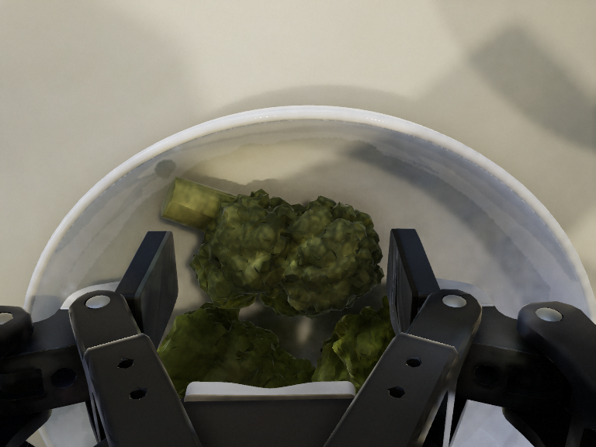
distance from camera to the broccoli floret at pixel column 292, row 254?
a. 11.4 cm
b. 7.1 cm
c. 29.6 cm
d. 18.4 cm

d

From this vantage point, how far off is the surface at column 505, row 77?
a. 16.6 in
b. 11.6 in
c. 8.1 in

c

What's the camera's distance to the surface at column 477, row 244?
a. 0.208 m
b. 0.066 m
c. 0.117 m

a

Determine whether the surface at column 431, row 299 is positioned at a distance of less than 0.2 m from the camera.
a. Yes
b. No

a

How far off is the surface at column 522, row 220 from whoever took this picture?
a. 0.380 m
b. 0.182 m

b

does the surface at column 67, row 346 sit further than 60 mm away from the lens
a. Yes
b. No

a

